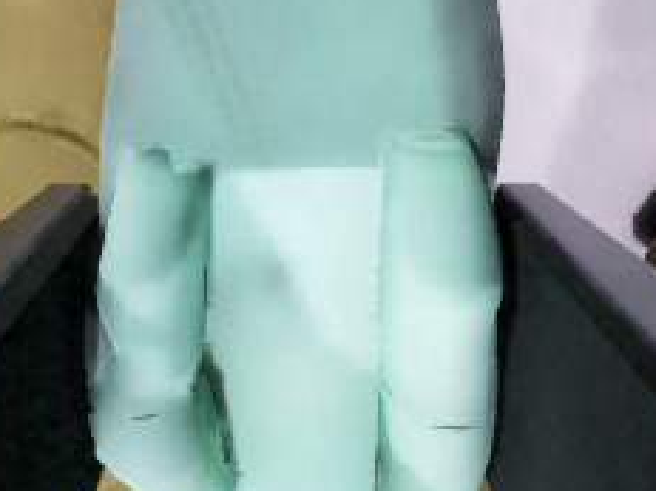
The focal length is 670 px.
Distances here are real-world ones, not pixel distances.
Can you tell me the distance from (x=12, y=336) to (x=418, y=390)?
0.107 feet

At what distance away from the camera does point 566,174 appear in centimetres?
14.3

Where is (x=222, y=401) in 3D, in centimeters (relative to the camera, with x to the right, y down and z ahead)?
(-1.2, 1.7, 7.1)

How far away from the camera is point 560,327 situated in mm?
48

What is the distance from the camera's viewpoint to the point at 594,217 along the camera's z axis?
0.481 feet

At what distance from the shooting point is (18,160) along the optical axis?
0.377 feet

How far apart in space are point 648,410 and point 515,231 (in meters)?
0.024

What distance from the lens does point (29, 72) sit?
0.365ft

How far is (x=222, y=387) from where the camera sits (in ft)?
0.230

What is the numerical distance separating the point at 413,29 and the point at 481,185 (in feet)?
0.048

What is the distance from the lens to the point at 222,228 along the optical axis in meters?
0.064

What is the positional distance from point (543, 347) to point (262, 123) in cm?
3.0

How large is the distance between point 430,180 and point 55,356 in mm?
33

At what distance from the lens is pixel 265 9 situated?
58mm

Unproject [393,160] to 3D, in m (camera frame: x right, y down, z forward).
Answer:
(0.005, -0.007, 0.060)

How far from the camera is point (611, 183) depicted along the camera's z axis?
144 millimetres

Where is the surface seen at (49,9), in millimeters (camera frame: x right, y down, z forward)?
(-45, -37, 108)
